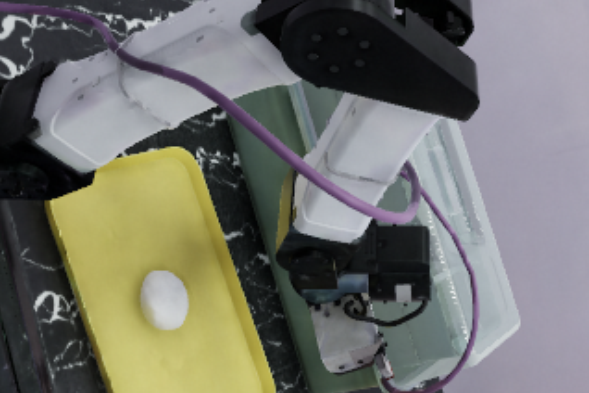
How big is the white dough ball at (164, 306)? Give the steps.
Actual size ~ 5.8 cm
Endpoints: (164, 271), (164, 329)
Apparent size = 329 - 271 = 58 px
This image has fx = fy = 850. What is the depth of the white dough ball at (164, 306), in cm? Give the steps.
Distance = focal length * actual size / apparent size = 850 * 5.8 / 58 = 85.0 cm
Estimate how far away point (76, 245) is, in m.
0.769
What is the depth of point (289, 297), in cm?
100.1
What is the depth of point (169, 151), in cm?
90.5
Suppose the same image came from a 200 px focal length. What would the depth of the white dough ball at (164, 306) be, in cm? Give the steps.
Distance = focal length * actual size / apparent size = 200 * 5.8 / 58 = 20.0 cm
